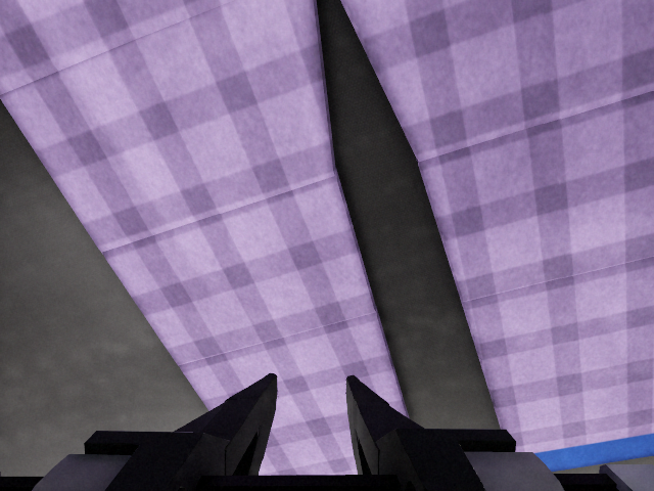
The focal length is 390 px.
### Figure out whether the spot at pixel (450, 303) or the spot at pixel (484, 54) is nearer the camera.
spot at pixel (484, 54)

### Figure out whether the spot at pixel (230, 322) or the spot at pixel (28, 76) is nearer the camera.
spot at pixel (28, 76)

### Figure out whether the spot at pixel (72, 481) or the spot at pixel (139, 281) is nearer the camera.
spot at pixel (72, 481)

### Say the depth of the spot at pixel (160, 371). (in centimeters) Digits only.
25.7

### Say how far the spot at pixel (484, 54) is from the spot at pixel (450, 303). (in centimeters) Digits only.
12.9

